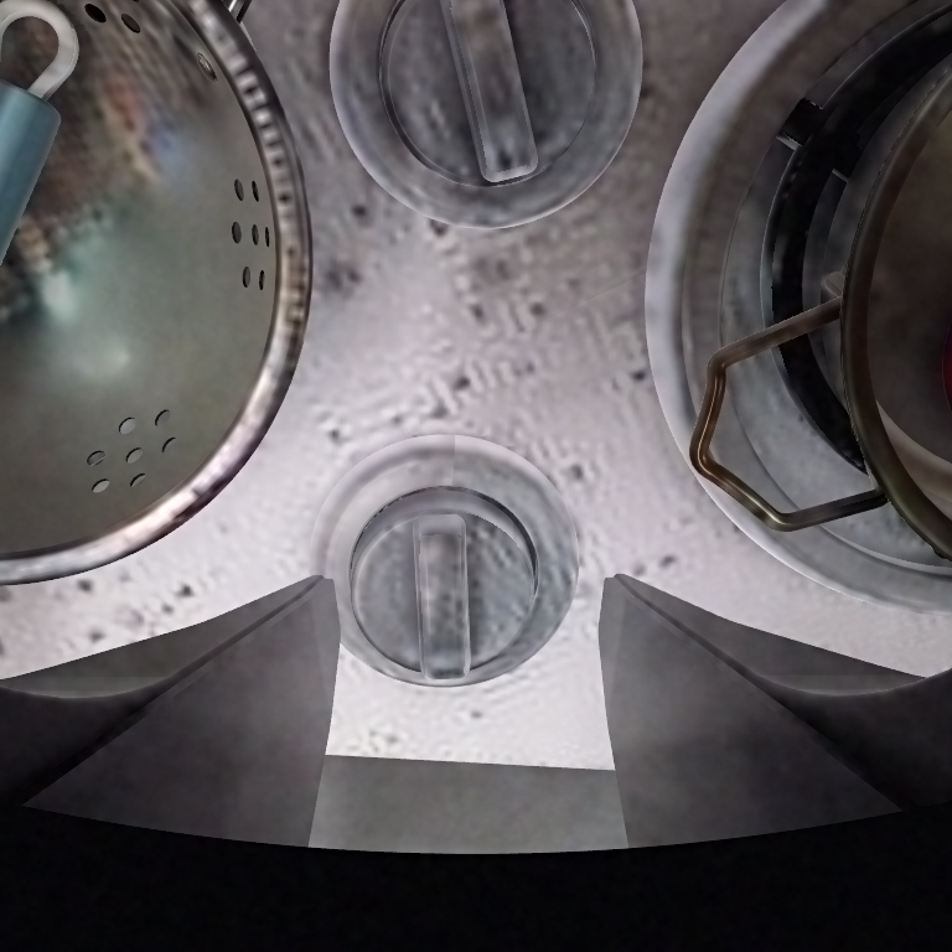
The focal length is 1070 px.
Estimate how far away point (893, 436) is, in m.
0.19
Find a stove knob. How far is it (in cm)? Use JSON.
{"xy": [462, 579], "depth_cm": 19.8}
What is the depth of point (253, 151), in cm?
14.5
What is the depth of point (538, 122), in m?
0.18
